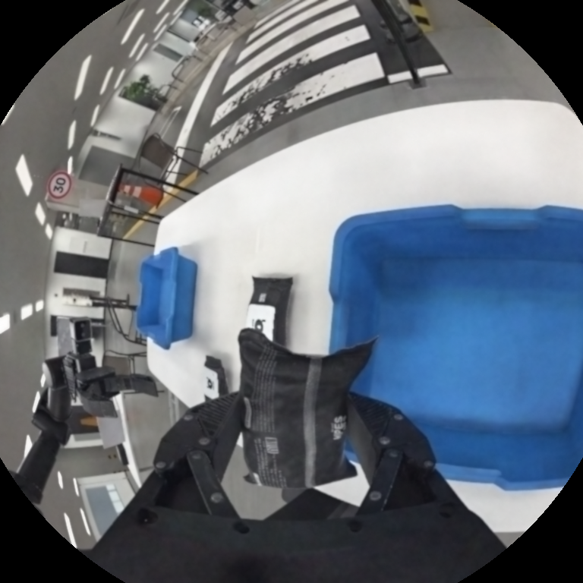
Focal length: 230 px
Question: What's the depth of the point at column 165, row 318 in this frame?
A: 95cm
B: 65cm
C: 44cm
Answer: B: 65cm

Question: Next: depth of the blue bin at pixel column 156, row 298 minus depth of the point at column 436, row 442.
A: 15cm
B: 52cm
C: 97cm
D: 28cm
Answer: B: 52cm

Question: Figure out the depth difference between the point at column 306, row 111 and the closer point at column 504, row 234
A: 124cm
B: 179cm
Answer: A: 124cm

Question: Depth to the black package at pixel column 281, row 455, please.
A: 8cm
B: 12cm
Answer: B: 12cm

Question: Is the distance from the camera to the point at column 344, row 152 greater than the distance to the point at column 396, row 181?
A: Yes
B: No
Answer: A: Yes

Question: What distance is the point at column 307, row 299 from the camera at?
A: 117cm
B: 62cm
C: 33cm
D: 221cm
Answer: C: 33cm

